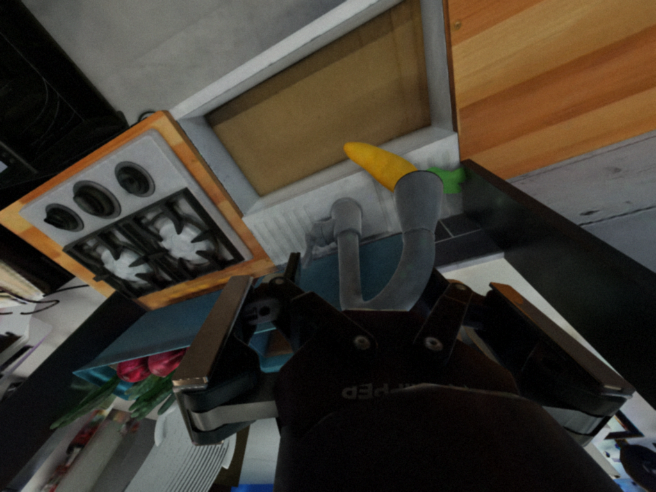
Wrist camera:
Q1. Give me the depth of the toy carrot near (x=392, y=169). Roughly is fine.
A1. 26 cm

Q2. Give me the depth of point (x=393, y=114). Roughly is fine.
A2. 34 cm

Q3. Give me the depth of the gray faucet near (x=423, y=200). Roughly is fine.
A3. 15 cm

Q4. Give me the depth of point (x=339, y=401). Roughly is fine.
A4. 6 cm

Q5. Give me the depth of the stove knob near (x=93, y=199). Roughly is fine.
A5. 30 cm

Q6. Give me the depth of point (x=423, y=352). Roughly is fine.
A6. 7 cm

